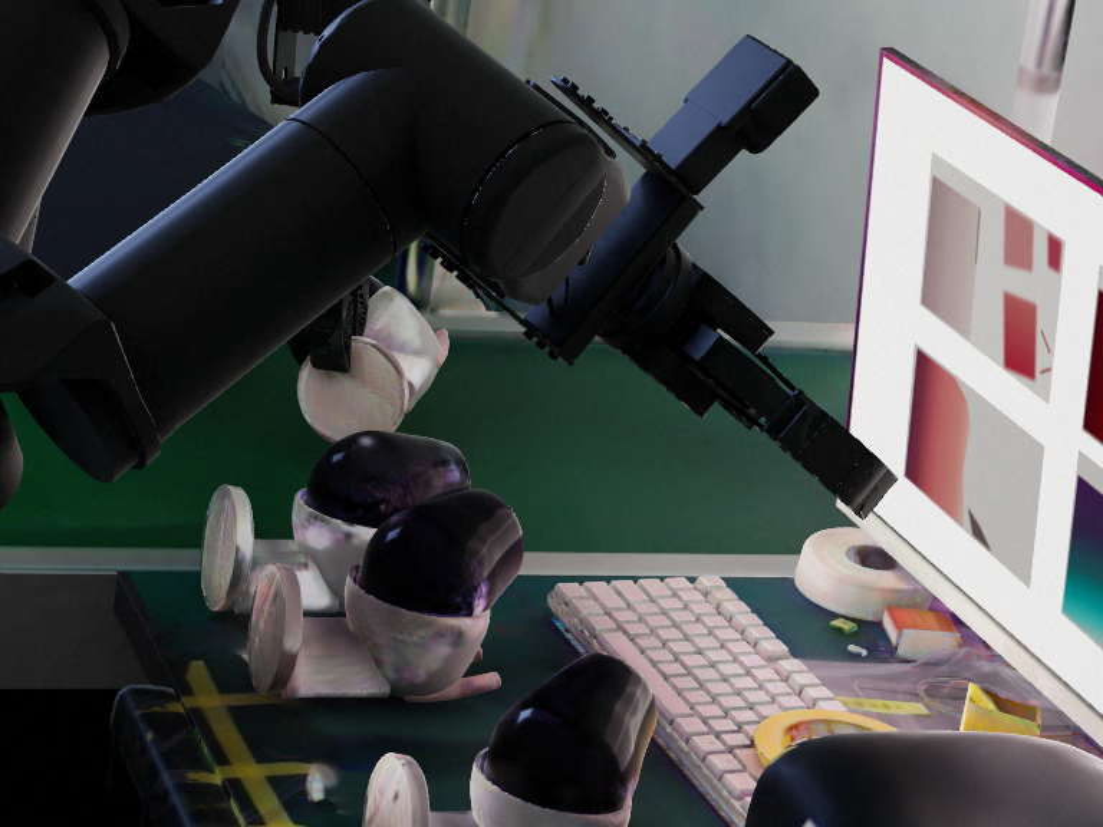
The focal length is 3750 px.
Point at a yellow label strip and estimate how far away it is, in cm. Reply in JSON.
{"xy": [869, 705], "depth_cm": 231.5}
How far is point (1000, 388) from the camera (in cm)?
225.6
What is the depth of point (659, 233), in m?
1.703
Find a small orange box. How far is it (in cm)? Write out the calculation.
Location: (937, 632)
Opposite edges: (884, 630), (962, 639)
Span in pixels = √((962 - 884)² + (639 - 630)²) = 79 px
True span ≈ 5.3 cm
Distance = focal length × true span / span in pixels = 3750 × 5.3 / 79 = 251.6 cm
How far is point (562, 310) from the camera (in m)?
1.716
